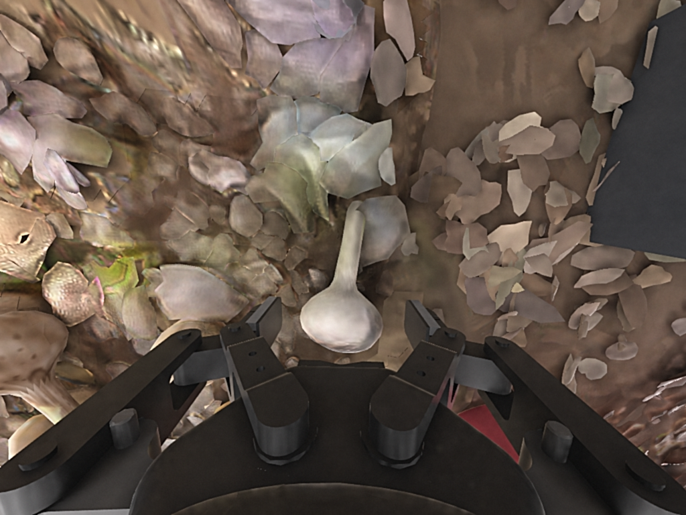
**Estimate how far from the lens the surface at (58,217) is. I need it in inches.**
5.5 in

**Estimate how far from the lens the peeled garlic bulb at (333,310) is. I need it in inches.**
5.3 in

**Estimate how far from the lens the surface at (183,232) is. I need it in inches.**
6.0 in

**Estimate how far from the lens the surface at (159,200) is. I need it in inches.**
5.9 in

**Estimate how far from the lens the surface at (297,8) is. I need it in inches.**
4.3 in

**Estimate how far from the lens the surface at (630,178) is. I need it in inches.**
6.0 in

